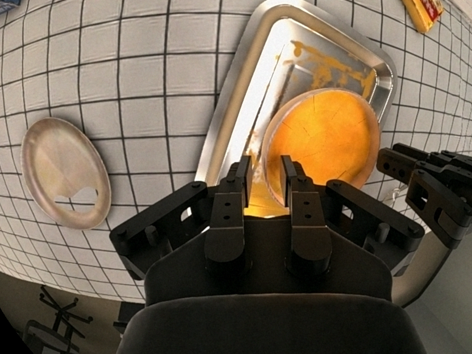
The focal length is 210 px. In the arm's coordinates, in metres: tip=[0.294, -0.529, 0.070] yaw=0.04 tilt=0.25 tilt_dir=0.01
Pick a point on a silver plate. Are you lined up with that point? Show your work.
Silver plate: pixel (49, 148)
Going straight down, the gripper lands at: (264, 168)
Error right in the image ≈ -0.233 m
Error up in the image ≈ 0.018 m
Image right, in the arm's axes = (cos(yaw), sin(yaw)) = (cos(0.04), sin(0.04)) = (0.999, 0.040)
Image up, in the arm's axes = (-sin(yaw), cos(yaw)) = (-0.040, 0.999)
Move = error right × image right + error up × image up = -0.233 × (0.999, 0.040) + 0.018 × (-0.040, 0.999) = (-0.233, 0.009) m
New position = tip + move = (0.294, -0.529) + (-0.233, 0.009) = (0.061, -0.520) m
Distance to move = √((-0.233)² + 0.009²) = 0.233 m
Lined up (within 0.02 m)? 0.233 ≥ 0.02, so no
